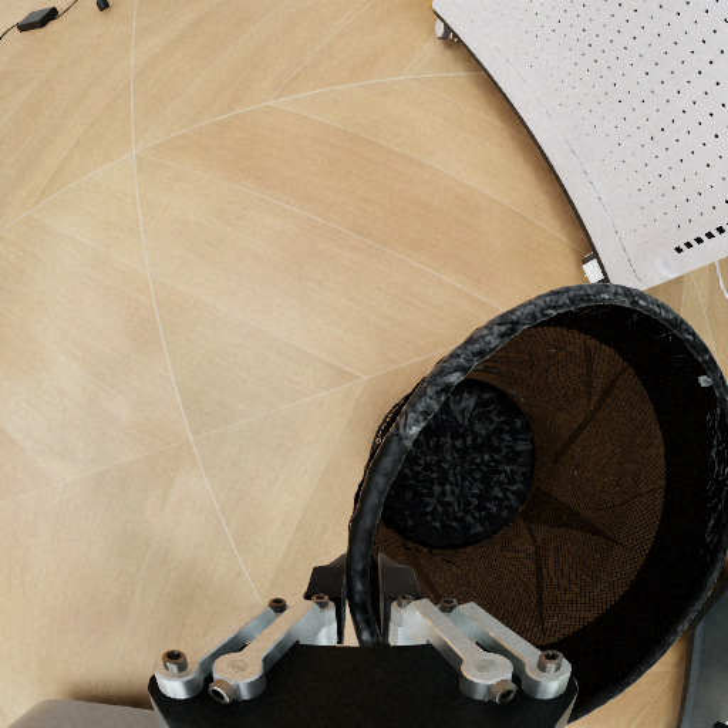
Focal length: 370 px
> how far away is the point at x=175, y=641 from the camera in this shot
335 millimetres
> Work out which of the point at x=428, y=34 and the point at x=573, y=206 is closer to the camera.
The point at x=573, y=206
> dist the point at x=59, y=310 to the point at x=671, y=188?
697 millimetres
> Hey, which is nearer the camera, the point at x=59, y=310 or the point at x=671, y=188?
The point at x=671, y=188
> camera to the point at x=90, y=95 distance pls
398 millimetres
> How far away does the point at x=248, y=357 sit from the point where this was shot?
383 millimetres
